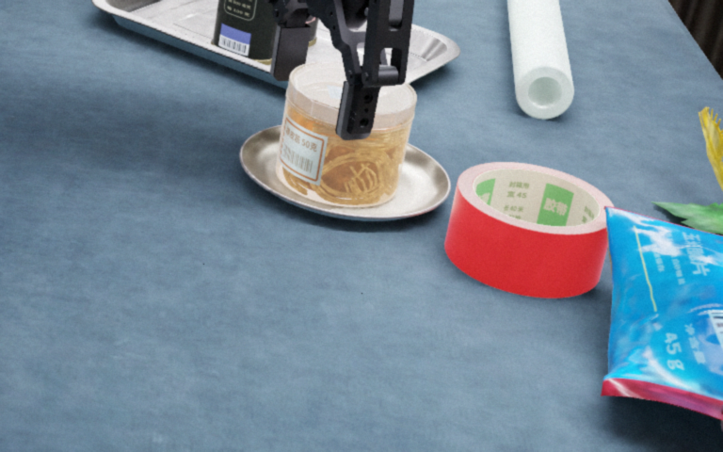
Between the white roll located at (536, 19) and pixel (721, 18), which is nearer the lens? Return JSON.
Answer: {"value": "white roll located at (536, 19)"}
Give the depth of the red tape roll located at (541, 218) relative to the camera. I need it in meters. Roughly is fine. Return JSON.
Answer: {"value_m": 1.12}
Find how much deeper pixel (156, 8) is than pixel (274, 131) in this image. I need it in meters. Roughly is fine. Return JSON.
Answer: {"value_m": 0.20}
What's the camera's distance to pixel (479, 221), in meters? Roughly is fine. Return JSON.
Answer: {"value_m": 1.05}
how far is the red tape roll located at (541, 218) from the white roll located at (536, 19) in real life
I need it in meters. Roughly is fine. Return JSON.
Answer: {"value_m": 0.31}
